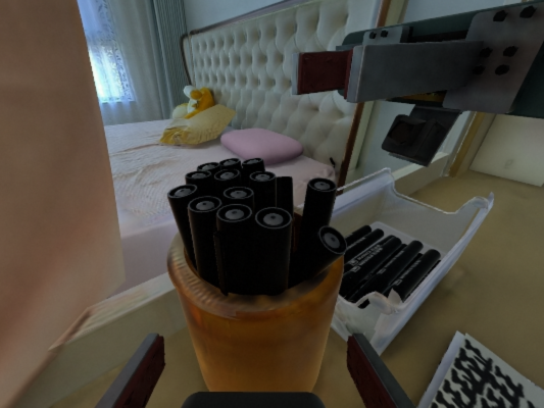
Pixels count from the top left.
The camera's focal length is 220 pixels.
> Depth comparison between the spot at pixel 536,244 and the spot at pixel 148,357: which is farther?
The spot at pixel 536,244
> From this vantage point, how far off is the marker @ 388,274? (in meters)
Roughly 0.220 meters
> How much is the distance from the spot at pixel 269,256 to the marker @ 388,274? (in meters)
Roughly 0.181 meters
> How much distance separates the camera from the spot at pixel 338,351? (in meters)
Roughly 0.184 meters
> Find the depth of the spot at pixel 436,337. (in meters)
Roughly 0.200 meters
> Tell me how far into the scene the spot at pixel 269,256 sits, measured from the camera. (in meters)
Roughly 0.084 meters
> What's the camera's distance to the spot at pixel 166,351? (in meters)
Roughly 0.174 meters
